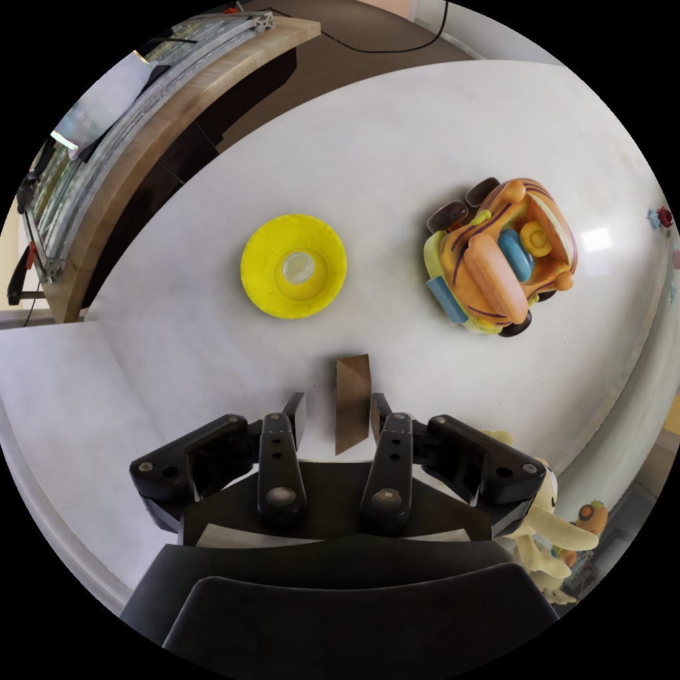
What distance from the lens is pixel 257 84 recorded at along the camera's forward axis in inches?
8.31

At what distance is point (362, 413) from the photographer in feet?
0.47

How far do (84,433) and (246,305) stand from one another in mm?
161

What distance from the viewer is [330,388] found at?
0.17 metres

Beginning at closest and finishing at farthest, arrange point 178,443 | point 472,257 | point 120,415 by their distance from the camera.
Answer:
point 178,443, point 472,257, point 120,415

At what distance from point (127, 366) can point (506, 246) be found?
0.972ft

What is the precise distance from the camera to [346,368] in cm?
14.1

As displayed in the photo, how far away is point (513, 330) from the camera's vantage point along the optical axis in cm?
13.4

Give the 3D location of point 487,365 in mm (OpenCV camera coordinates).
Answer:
(113, 20, 164)

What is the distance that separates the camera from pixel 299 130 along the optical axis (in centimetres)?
14.4

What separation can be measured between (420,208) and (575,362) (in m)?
0.21

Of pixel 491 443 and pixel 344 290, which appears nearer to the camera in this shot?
pixel 491 443

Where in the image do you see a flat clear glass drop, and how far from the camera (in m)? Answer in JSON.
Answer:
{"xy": [302, 270], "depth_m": 0.140}

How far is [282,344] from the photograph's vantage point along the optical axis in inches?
6.37

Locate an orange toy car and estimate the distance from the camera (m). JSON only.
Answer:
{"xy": [487, 295], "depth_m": 0.109}

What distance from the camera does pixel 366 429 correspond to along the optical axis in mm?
145

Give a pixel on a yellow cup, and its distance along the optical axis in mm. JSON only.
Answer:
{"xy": [315, 299], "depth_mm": 156}

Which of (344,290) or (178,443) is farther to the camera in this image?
(344,290)

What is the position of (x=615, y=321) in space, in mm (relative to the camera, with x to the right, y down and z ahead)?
(338, -22, 160)

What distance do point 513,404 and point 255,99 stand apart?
0.53 m
